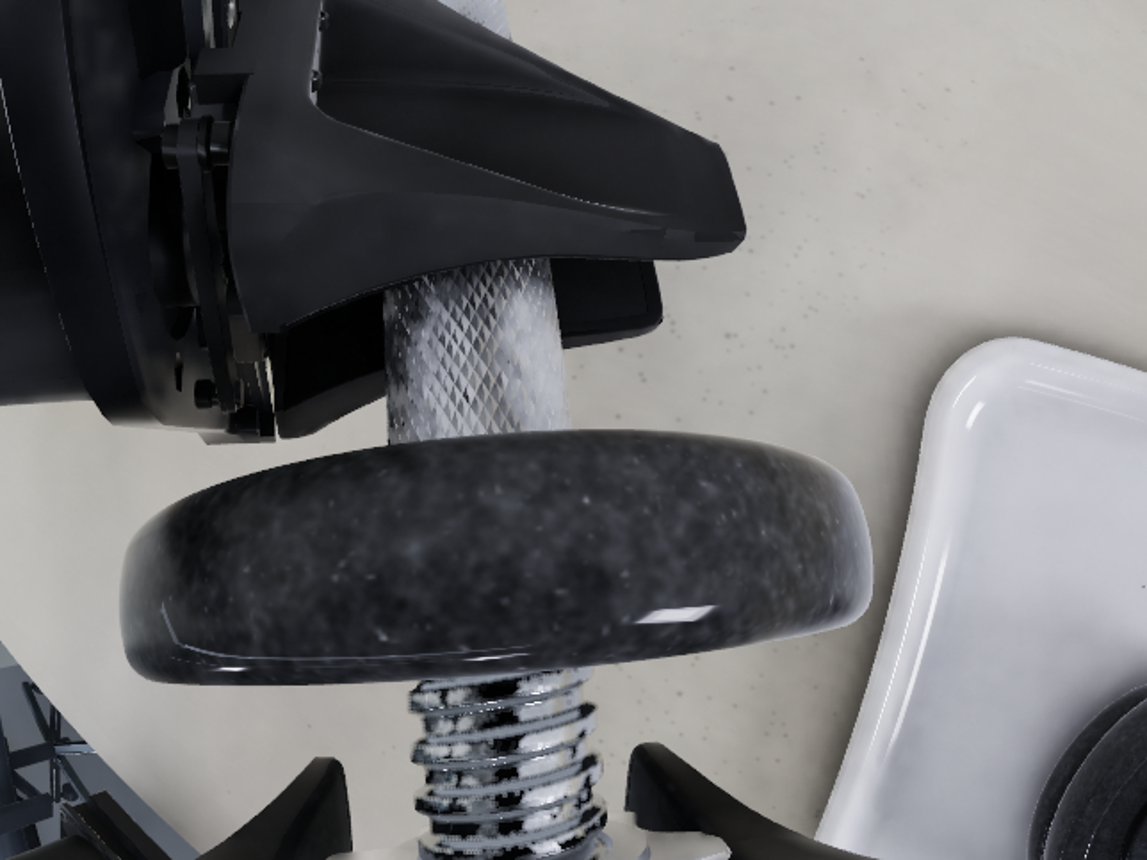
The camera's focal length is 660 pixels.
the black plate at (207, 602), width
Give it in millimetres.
Around 15 mm across.

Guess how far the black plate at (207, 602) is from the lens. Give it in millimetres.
Around 45 mm.

